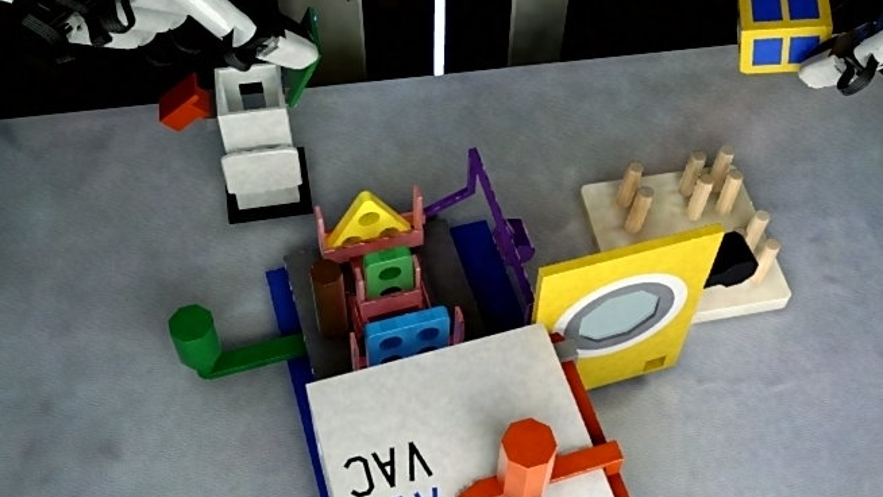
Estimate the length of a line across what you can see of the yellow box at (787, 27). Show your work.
Actual size ≈ 4.4 cm
Edge pixels: (737, 30), (832, 25)
Size in pixels = √((832 - 737)² + (30 - 25)²) = 95 px
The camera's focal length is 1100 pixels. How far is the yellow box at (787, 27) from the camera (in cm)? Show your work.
Distance = focal length · actual size / size in pixels = 1100 · 4.4 / 95 = 50.9 cm
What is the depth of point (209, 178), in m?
0.711
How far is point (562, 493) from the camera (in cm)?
49.4
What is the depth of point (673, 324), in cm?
60.0
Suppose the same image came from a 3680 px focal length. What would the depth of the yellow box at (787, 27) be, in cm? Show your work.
Distance = focal length · actual size / size in pixels = 3680 · 4.4 / 95 = 170.4 cm
